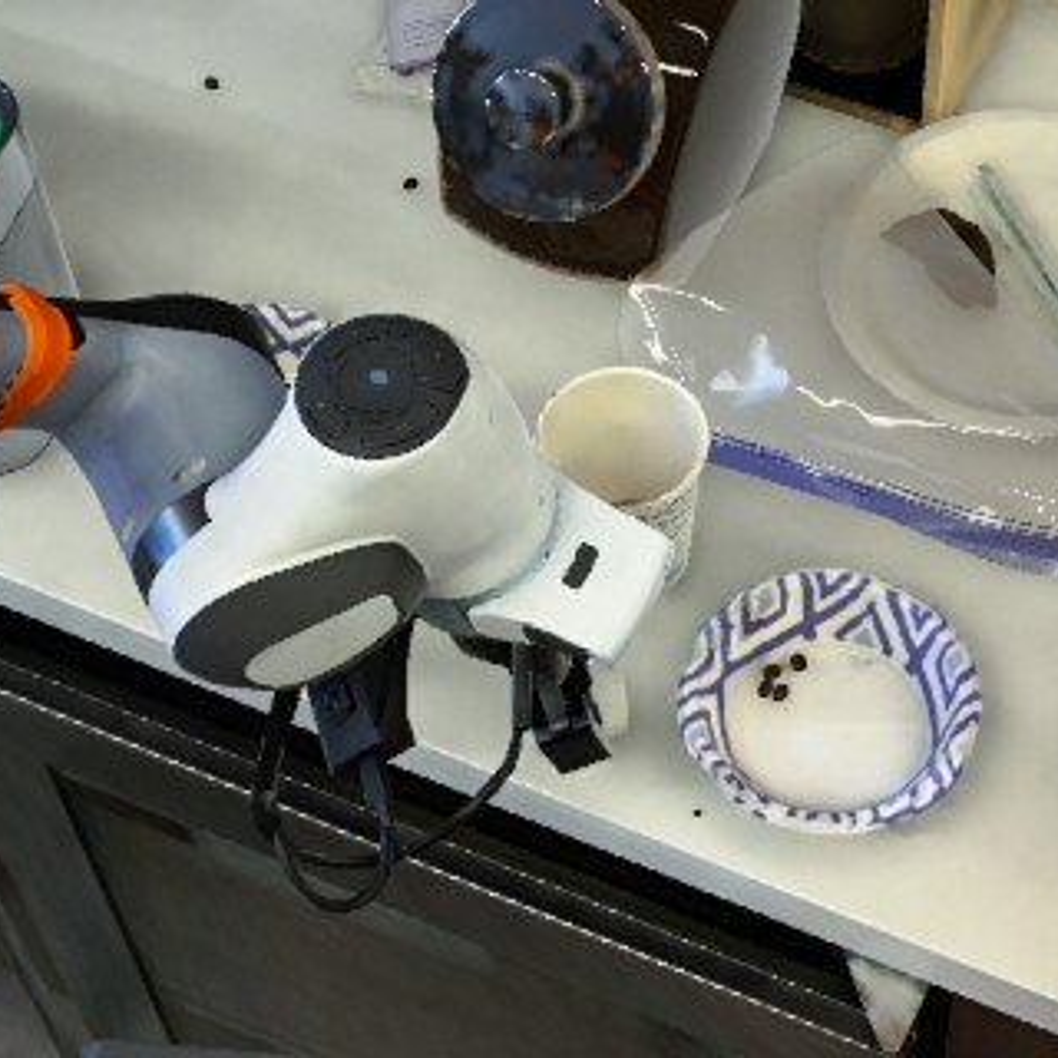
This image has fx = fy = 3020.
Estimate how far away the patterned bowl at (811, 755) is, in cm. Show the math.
Physical size: about 15.0 cm
Opposite edges: (688, 654), (971, 749)
Apparent size = sqrt((971 - 688)^2 + (749 - 654)^2) = 299 px
Depth = focal length * physical size / apparent size = 3020 * 15.0 / 299 = 151.5 cm
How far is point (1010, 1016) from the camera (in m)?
1.535
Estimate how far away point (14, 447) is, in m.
1.686
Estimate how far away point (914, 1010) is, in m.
1.524
